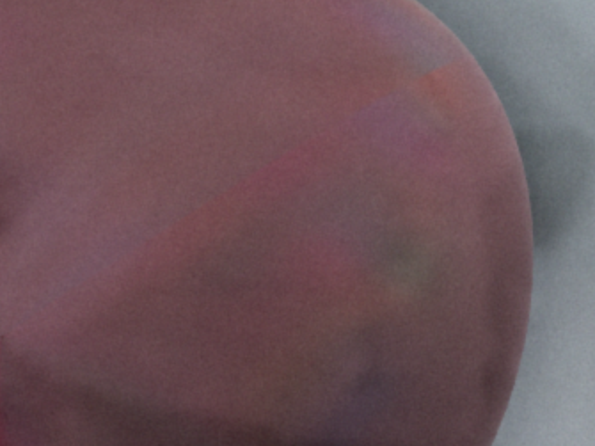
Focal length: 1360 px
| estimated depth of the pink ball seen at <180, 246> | 91 mm |
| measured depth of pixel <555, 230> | 145 mm |
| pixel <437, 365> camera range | 102 mm |
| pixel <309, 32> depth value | 101 mm |
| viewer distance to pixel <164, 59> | 96 mm |
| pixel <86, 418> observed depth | 91 mm |
